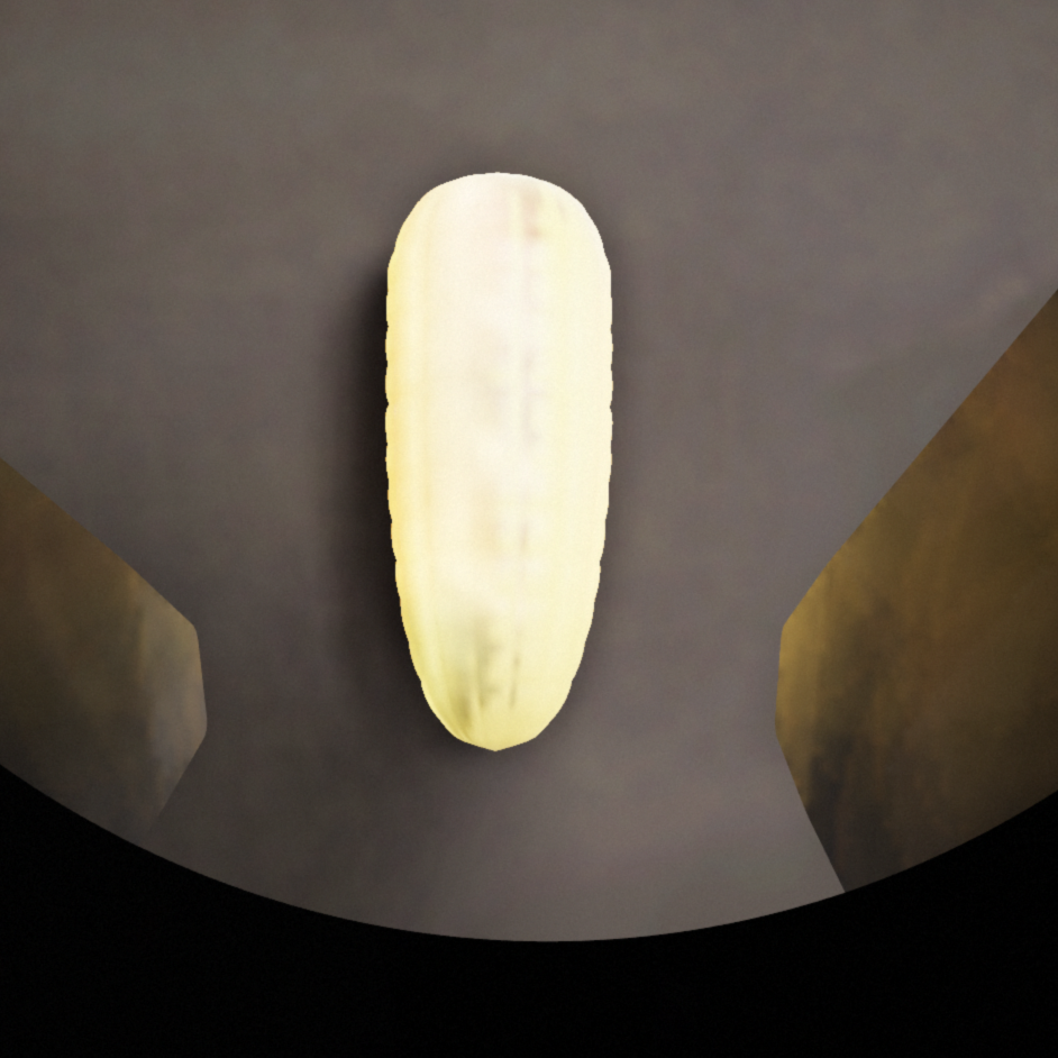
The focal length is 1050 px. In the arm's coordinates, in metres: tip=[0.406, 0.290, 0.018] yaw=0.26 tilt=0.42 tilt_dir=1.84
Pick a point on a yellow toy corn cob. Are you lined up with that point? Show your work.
Yellow toy corn cob: pixel (499, 295)
Where the gripper would land: (507, 655)
Gap right in the picture ≈ -0.001 m
Gap up in the picture ≈ 0.048 m
Picture right, in the arm's axes = (cos(yaw), sin(yaw)) = (cos(0.26), sin(0.26)) = (0.966, 0.257)
Picture up, in the arm's axes = (-sin(yaw), cos(yaw)) = (-0.257, 0.966)
Move = gap right × picture right + gap up × picture up = -0.001 × (0.966, 0.257) + 0.048 × (-0.257, 0.966) = (-0.013, 0.046) m
Target = tip + move = (0.406, 0.290) + (-0.013, 0.046) = (0.393, 0.336) m
Distance to move = √((-0.013)² + 0.046²) = 0.048 m
Lined up (within 0.02 m)? 0.048 ≥ 0.02, so no
